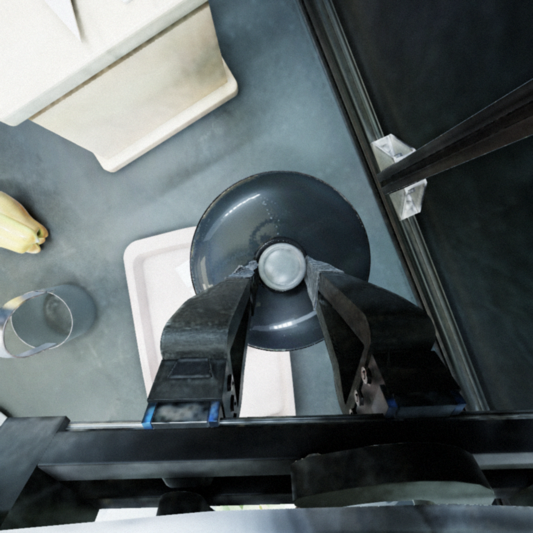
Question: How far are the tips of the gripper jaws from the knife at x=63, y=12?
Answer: 17.3 cm

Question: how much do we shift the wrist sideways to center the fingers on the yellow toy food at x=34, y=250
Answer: 23.4 cm left

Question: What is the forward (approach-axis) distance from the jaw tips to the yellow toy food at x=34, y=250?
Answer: 9.6 cm

